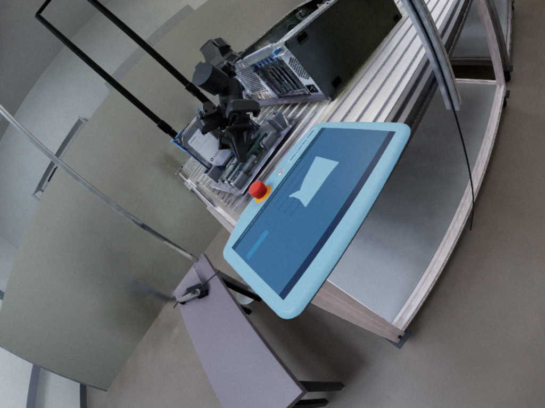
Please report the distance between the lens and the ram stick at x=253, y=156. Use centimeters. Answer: Approximately 53.8 cm.
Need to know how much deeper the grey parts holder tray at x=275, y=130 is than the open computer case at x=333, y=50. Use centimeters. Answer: Approximately 10.4 cm.
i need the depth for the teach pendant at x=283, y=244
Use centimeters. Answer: Approximately 33.1 cm.
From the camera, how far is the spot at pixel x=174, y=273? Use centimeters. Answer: Approximately 179.2 cm.
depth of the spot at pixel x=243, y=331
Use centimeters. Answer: Approximately 71.3 cm.
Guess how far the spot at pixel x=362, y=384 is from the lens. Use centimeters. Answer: Approximately 68.7 cm.
